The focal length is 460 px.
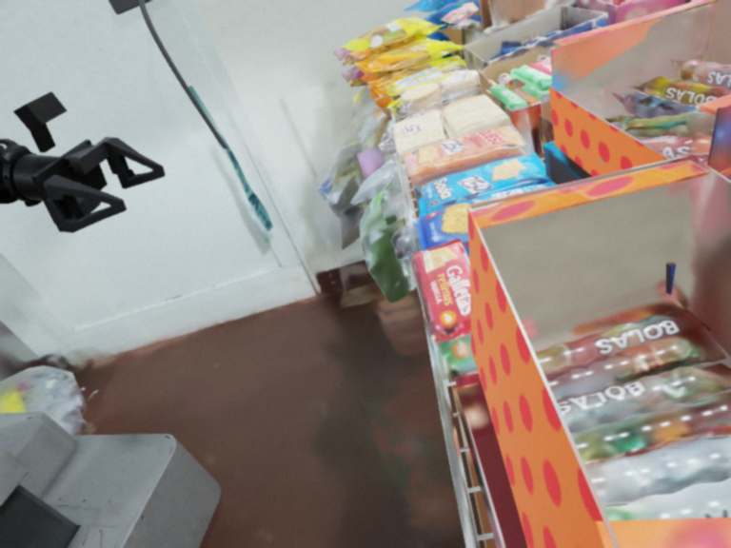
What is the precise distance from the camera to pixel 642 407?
0.666 feet

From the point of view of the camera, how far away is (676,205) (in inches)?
9.05

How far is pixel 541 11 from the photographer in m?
0.761

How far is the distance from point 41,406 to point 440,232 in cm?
152.4

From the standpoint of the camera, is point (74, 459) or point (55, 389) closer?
point (74, 459)

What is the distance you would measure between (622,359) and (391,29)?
29.44 inches

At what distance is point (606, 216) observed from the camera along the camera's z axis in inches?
9.09

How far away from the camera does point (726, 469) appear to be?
0.567ft

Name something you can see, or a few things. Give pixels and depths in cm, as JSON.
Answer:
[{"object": "light blue cracker pack", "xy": [441, 192], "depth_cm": 43.3}, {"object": "salmon orange cracker pack", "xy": [467, 145], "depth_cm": 47.6}]

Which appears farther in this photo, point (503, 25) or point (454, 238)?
point (503, 25)

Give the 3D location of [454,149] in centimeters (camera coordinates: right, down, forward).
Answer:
(9.1, -12.7, 47.5)

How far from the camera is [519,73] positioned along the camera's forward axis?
1.808ft

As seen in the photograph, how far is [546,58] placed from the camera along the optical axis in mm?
628

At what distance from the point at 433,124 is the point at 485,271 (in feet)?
1.268

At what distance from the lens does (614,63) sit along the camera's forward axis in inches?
13.94

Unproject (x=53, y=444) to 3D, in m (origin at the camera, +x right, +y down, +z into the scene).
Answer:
(-0.655, 0.359, 0.976)

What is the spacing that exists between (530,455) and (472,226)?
0.101m

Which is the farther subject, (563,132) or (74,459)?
(74,459)
